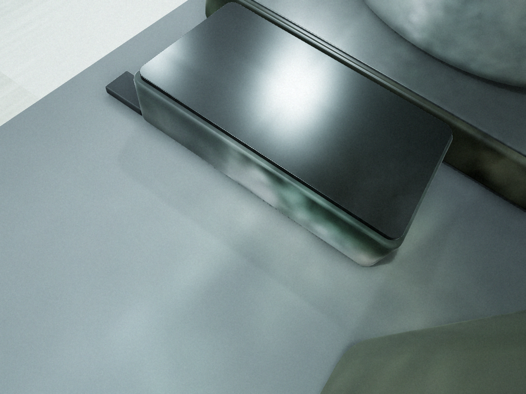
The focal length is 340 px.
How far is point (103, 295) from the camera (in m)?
0.109
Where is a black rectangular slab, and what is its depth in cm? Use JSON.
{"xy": [245, 85], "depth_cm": 12.6}
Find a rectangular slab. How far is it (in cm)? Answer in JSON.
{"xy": [344, 239], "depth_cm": 11.8}
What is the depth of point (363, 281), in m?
0.124
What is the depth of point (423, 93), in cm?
14.1
